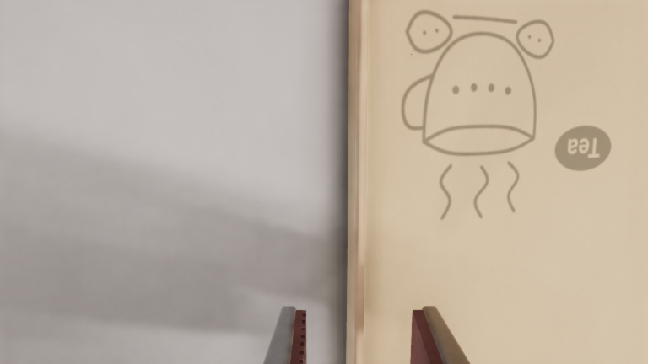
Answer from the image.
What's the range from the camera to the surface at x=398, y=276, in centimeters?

Roughly 20.2 centimeters.

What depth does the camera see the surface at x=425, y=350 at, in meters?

Roughly 0.144 meters.

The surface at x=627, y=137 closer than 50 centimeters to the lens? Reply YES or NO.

YES.

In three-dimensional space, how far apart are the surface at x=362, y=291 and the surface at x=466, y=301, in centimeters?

Roughly 5.6 centimeters.

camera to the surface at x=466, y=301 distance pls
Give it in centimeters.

Roughly 21.6 centimeters.

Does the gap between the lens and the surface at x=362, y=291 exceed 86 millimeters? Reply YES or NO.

YES.

